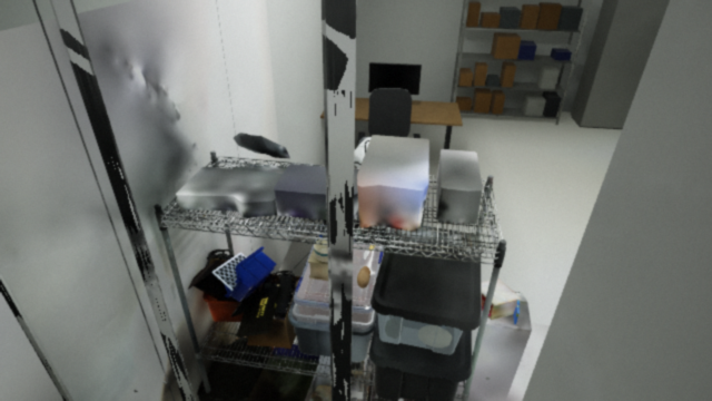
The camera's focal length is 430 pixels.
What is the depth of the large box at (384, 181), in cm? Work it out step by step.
Actual size ≈ 25.8 cm
Edge pixels: (357, 180), (428, 185)
Size in the image = √((428 − 357)² + (185 − 180)²) = 71 px
Depth = focal length × actual size / size in the image = 430 × 25.8 / 71 = 156.3 cm
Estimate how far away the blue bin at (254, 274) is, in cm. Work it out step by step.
Actual size ≈ 14.6 cm
Edge pixels: (237, 264), (258, 286)
Size in the image = √((258 − 237)² + (286 − 264)²) = 30 px
Depth = focal length × actual size / size in the image = 430 × 14.6 / 30 = 209.3 cm
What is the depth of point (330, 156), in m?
0.775
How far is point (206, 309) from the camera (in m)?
2.353
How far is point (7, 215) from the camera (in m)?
1.122
